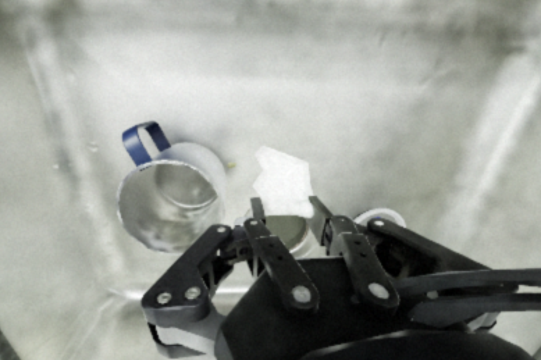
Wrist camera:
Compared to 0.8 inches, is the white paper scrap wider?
Yes

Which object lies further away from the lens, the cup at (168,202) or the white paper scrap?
The cup

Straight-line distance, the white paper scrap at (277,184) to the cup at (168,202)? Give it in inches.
6.5 inches

